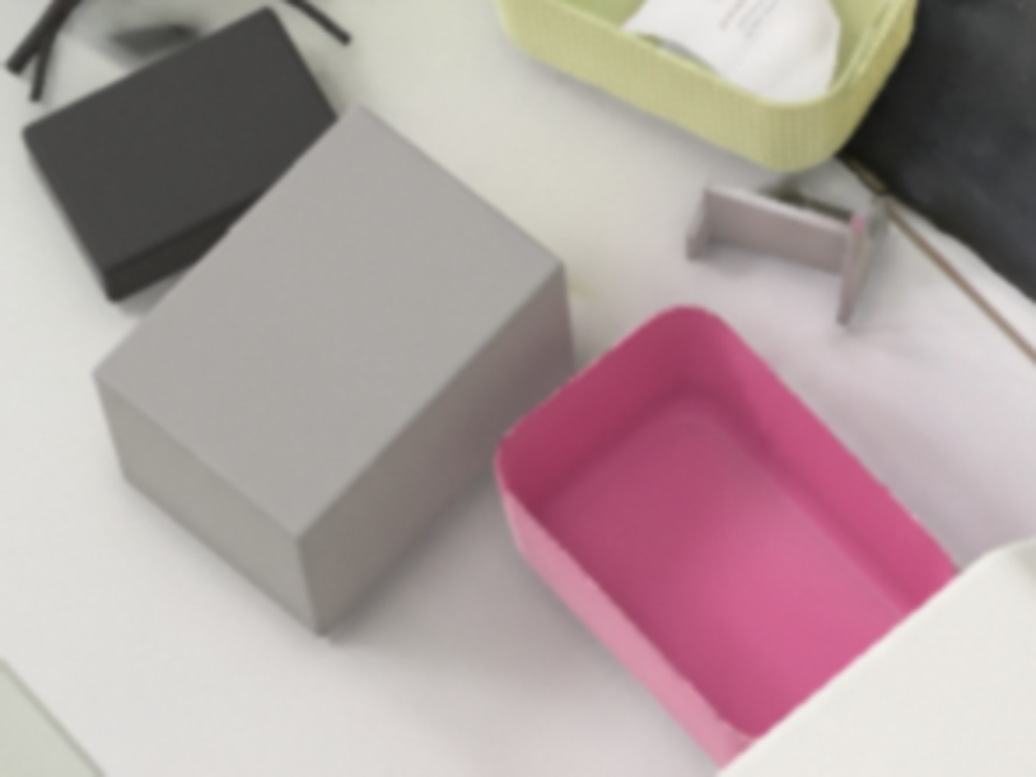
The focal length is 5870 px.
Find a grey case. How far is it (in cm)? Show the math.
Location: (243, 442)
Edge pixels: (185, 528), (490, 206)
Size in pixels = √((490 - 185)² + (528 - 206)²) = 444 px
True size ≈ 18.5 cm
Distance from the camera = focal length · true size / size in pixels = 5870 · 18.5 / 444 = 244.6 cm
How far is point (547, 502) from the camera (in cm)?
242.7
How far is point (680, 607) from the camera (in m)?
2.413
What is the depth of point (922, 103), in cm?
251.1
